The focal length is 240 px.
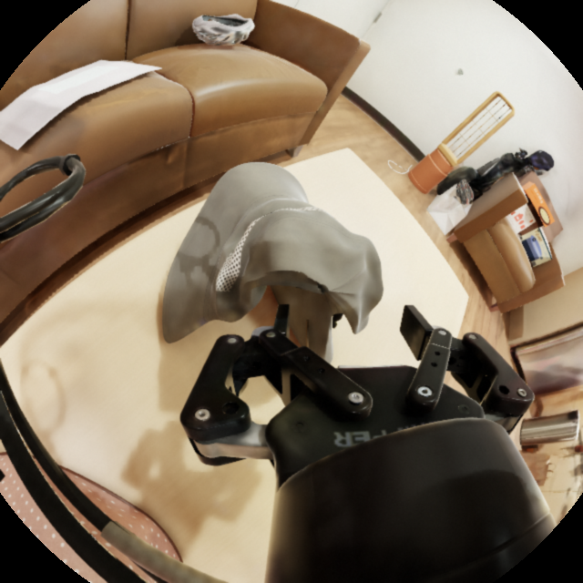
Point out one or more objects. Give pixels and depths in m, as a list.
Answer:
- orange carton (532, 190): 0.929 m
- white bag (454, 208): 1.374 m
- grey hat (336, 262): 0.140 m
- white mailer (121, 75): 0.316 m
- floor-standing appliance (421, 176): 1.490 m

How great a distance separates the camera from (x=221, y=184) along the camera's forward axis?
0.229 metres

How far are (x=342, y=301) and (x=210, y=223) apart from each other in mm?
150

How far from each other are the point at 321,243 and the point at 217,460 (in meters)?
0.121

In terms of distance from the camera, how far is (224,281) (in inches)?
6.28

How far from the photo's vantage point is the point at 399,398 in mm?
78

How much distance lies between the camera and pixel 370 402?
71 mm

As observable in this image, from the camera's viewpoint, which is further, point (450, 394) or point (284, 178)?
point (284, 178)

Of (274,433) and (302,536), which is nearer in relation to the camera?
(302,536)

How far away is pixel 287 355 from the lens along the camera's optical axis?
0.096m

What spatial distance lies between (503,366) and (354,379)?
75 mm

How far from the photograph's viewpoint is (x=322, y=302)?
0.244 metres

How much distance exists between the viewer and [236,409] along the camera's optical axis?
76 mm

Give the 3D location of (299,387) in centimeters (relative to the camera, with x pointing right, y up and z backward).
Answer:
(0.3, -4.3, -10.2)

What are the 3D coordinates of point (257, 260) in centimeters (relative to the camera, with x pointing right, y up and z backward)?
(-1.9, 1.7, -13.3)

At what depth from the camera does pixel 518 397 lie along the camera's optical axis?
6.1 cm

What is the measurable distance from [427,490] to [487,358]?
0.096 meters
